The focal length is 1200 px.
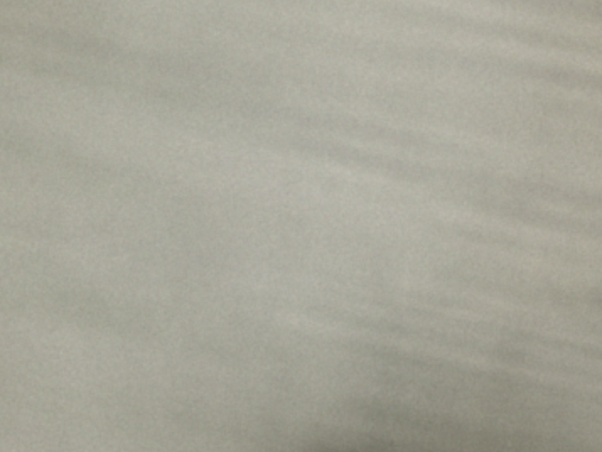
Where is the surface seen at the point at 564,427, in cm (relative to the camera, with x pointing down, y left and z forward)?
(3.9, -5.1, 23.0)

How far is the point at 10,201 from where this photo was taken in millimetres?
236

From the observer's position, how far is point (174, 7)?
23.2 centimetres

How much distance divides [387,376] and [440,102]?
0.177 feet

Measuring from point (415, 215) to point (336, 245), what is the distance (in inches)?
0.64

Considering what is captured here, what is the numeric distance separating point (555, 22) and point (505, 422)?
0.253 ft

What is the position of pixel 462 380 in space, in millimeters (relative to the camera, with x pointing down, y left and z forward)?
(30, -31, 231)

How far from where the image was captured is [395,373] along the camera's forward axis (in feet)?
0.762

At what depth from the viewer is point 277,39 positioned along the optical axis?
0.231 metres

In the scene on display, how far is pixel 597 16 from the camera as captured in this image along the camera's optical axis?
0.745ft

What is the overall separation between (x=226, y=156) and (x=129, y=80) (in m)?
0.024

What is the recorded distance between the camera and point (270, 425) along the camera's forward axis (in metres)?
0.234

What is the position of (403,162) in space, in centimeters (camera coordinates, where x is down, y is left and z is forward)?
(-1.2, -2.0, 23.0)

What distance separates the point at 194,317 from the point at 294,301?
0.064 feet

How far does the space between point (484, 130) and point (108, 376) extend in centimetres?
8.7

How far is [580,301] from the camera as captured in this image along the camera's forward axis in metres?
0.229

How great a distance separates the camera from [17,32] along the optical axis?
0.234 meters

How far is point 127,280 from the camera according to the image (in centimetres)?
23.5
